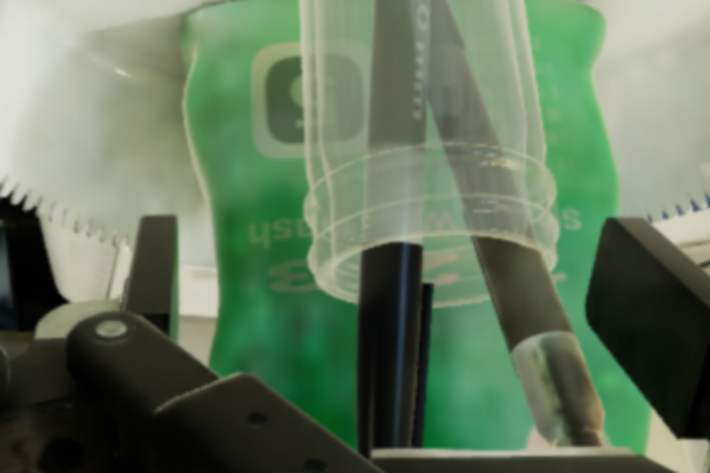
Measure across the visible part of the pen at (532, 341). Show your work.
True size ~ 1.0 cm
Opposite edges: (509, 350), (572, 327)
Size in the image = sqrt((572 - 509)**2 + (350 - 327)**2) = 67 px
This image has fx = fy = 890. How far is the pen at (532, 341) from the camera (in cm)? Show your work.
Distance = focal length * true size / size in the image = 890 * 1.0 / 67 = 13.3 cm
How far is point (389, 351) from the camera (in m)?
0.17
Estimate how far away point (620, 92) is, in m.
0.28
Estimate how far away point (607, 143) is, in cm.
23.3
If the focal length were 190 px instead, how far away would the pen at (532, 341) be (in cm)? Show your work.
Distance = focal length * true size / size in the image = 190 * 1.0 / 67 = 2.8 cm
